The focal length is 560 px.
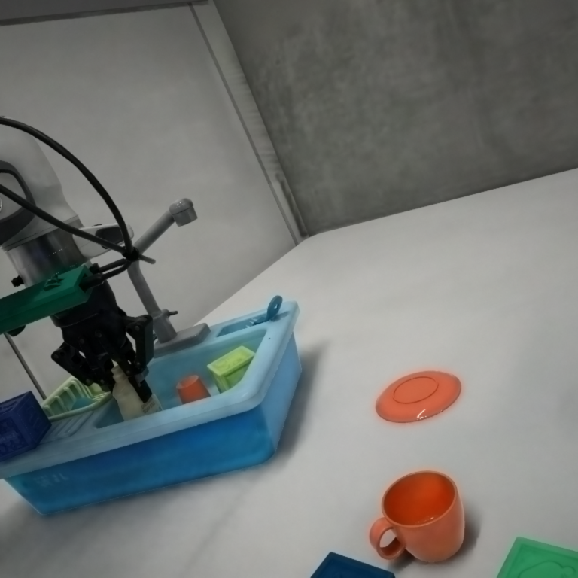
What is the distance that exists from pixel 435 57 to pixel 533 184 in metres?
0.358

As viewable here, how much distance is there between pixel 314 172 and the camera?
1.547m

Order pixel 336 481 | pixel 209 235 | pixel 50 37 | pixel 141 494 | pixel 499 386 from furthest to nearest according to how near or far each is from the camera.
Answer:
1. pixel 209 235
2. pixel 50 37
3. pixel 141 494
4. pixel 499 386
5. pixel 336 481

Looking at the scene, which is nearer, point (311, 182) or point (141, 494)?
point (141, 494)

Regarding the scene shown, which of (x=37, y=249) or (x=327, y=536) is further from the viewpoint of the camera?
(x=37, y=249)

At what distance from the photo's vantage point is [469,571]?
15.40 inches

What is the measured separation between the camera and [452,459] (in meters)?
0.505

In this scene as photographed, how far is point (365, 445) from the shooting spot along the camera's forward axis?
576 millimetres

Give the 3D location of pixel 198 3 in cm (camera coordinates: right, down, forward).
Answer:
(-23.0, -72.6, 141.6)

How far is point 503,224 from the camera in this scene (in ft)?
3.445

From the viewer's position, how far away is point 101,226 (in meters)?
0.627

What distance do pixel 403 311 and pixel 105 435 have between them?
0.468 m

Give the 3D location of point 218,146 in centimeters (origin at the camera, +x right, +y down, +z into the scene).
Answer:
(-17.7, -35.9, 140.2)

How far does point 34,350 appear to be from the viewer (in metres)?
0.966

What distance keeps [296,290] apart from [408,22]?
25.65 inches

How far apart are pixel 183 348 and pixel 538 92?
92.6 centimetres

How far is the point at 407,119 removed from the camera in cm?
134.6
